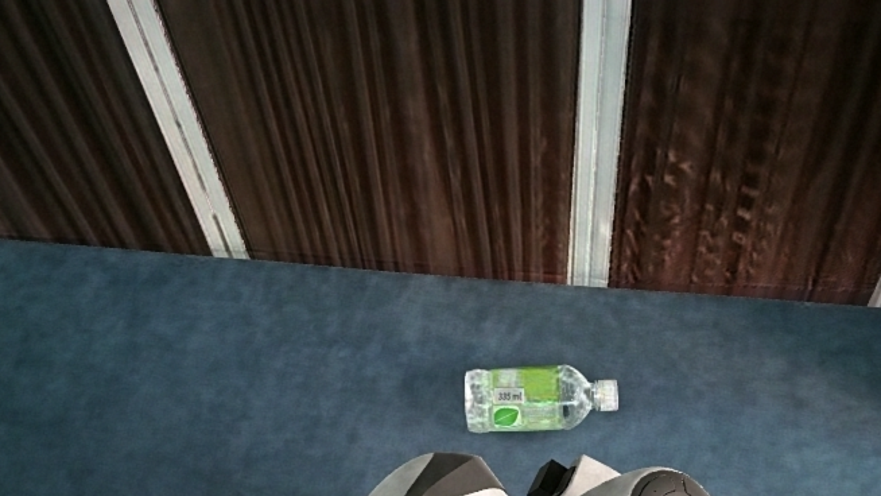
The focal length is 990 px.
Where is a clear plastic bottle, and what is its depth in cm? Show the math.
Position in the image: (509, 399)
Edge pixels: (465, 401), (600, 395)
Size in the image = sqrt((600 - 465)^2 + (401 - 395)^2) = 135 px
Real size: about 14.3 cm
Depth = focal length * real size / size in the image = 990 * 14.3 / 135 = 104.9 cm
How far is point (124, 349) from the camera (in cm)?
115.6
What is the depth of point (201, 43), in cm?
113.7
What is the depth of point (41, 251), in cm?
125.4
